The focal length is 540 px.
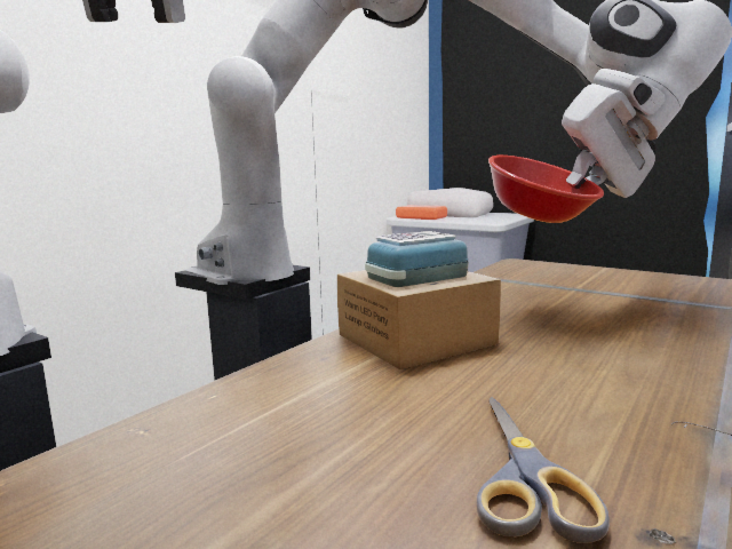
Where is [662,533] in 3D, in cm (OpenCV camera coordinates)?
(18.7, 16.3, 34.3)

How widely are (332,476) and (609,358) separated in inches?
15.16

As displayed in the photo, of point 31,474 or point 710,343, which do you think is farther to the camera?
point 710,343

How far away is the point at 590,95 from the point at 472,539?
0.604 metres

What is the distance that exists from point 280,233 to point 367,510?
0.702 metres

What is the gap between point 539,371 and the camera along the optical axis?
60.8 centimetres

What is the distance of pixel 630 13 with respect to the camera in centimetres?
74.7

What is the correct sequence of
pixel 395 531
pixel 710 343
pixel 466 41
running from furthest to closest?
pixel 466 41 → pixel 710 343 → pixel 395 531

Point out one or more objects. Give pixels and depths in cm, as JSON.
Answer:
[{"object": "brown cardboard box", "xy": [444, 312], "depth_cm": 63.8}, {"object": "grey scissors", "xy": [535, 477], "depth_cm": 38.9}, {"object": "blue rounded case", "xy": [431, 264], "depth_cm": 65.5}, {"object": "red bowl", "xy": [523, 189], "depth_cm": 70.7}, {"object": "white calculator", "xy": [431, 238], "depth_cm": 66.5}]

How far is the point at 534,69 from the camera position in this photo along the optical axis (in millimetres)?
2241

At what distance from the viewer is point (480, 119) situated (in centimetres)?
241.4

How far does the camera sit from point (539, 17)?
896 millimetres

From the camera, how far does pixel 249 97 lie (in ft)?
2.858

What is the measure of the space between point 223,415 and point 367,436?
146 mm

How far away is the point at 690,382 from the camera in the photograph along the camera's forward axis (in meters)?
0.568

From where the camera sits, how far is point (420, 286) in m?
0.644

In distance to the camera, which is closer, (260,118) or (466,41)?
(260,118)

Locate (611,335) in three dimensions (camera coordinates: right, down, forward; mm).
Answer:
(323, 81, 716)
